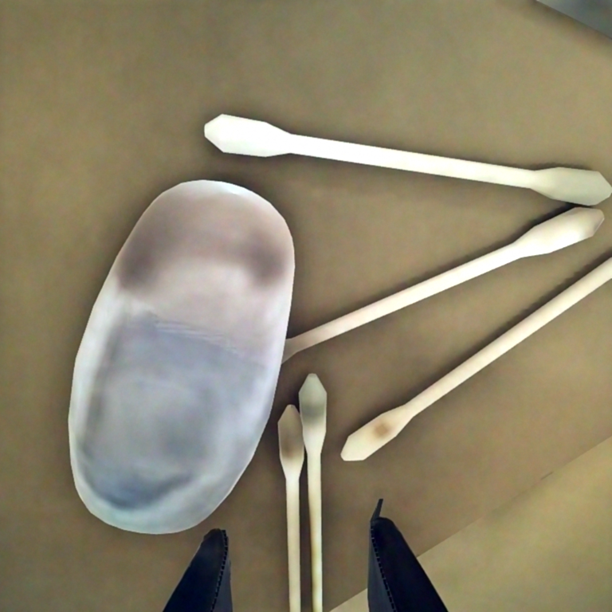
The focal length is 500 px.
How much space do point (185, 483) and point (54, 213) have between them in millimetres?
45

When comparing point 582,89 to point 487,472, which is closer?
point 582,89

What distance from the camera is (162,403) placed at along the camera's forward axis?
0.246 feet

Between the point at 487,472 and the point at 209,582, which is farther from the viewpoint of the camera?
the point at 487,472

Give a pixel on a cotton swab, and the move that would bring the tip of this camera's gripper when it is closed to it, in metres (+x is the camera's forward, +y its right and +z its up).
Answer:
[264,138], offset (-0.031, -0.004, 0.067)

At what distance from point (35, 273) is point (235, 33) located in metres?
0.047

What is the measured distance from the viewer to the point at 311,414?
0.285 feet

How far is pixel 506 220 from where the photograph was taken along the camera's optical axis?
7.6cm

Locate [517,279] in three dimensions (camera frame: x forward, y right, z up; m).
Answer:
(0.080, 0.034, 0.004)

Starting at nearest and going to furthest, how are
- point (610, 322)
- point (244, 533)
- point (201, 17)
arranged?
point (201, 17) → point (610, 322) → point (244, 533)

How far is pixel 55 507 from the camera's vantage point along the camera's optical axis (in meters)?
0.103

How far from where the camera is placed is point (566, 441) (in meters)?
0.096

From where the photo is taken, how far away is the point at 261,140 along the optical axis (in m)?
0.065

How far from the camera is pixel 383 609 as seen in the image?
0.255 ft

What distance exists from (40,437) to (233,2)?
8.1cm

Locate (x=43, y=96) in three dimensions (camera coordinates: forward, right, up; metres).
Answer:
(0.067, -0.035, 0.028)

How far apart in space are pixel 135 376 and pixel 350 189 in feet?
0.136

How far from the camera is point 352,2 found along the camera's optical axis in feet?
0.204
